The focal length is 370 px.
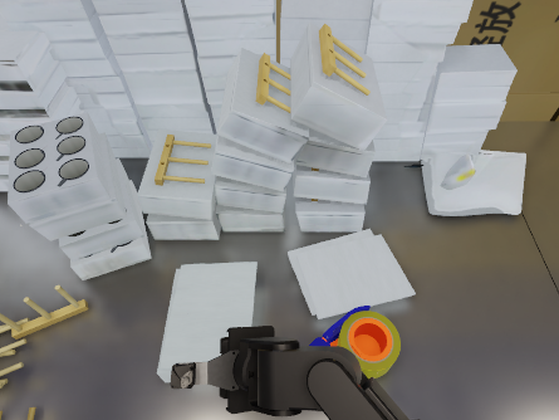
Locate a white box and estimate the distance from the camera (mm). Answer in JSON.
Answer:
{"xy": [493, 93], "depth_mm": 850}

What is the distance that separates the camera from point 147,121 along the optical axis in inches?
38.38

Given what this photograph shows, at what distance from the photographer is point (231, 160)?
70.5cm

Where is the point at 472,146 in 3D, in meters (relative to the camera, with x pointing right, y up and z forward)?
(0.513, 0.168, 0.978)

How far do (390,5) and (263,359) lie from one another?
0.660 meters

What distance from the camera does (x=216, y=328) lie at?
2.205ft

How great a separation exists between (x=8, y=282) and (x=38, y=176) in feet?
0.950

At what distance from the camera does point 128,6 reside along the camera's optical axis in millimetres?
751

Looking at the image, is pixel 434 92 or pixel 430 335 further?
pixel 434 92

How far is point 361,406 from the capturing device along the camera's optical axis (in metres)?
0.356

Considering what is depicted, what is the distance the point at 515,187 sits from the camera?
92.2 cm

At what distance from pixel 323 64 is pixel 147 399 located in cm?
65.1

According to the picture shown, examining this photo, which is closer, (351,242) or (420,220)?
(351,242)

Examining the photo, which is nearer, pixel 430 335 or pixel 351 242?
pixel 430 335

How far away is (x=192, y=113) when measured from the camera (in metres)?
0.953

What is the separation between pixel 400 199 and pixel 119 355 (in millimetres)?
712

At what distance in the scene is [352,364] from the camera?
1.264ft

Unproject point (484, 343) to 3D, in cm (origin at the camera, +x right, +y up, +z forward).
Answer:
(39.5, -25.8, 71.1)
